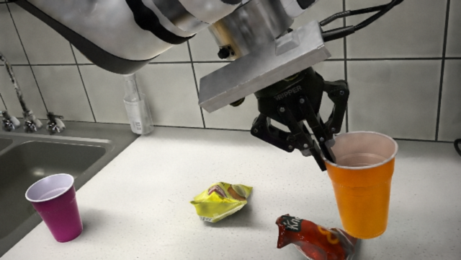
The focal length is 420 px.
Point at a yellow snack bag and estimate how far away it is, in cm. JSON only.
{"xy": [231, 197], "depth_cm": 82.5}
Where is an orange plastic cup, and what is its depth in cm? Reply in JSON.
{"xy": [357, 173], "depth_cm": 48.0}
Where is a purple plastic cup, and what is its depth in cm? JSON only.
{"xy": [42, 197], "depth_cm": 85.1}
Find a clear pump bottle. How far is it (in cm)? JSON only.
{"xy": [134, 92], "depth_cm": 118.0}
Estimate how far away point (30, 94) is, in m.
1.436
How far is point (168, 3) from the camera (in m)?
0.336
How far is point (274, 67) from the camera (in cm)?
37.5
